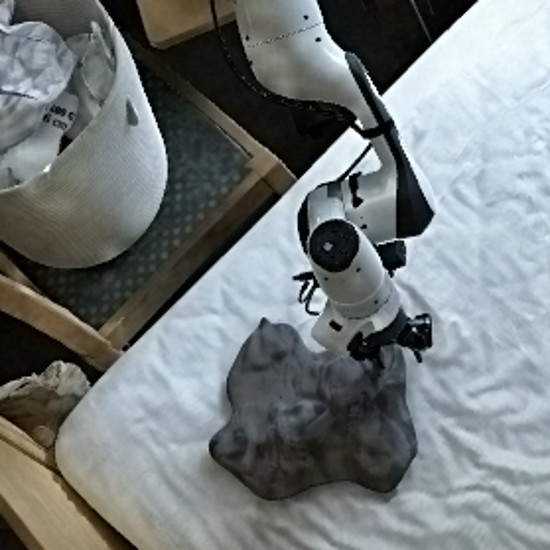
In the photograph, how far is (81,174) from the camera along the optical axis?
2219 millimetres

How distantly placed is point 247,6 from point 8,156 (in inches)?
21.07

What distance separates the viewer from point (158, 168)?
2444 millimetres

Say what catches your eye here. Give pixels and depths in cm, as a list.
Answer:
- dark grey cloth [365,430]: 214.9 cm
- cloth tote bag [36,409]: 237.1 cm

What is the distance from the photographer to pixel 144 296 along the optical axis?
2.477 m

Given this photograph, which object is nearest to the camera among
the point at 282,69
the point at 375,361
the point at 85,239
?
the point at 282,69

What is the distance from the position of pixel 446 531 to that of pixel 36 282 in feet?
2.844

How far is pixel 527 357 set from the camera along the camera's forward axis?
2.166 meters

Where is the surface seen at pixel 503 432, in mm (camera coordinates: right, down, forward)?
(331, 228, 2131)

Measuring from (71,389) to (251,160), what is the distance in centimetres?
48.7

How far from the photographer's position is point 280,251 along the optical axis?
2.368 metres

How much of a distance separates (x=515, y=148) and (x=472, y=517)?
1.918 ft

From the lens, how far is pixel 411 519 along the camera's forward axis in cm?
212.9

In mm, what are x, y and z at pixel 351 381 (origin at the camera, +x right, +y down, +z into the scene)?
(115, 159, 2197)

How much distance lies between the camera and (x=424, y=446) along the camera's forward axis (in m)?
2.163

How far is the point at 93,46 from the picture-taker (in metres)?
2.299

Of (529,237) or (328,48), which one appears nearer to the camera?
(328,48)
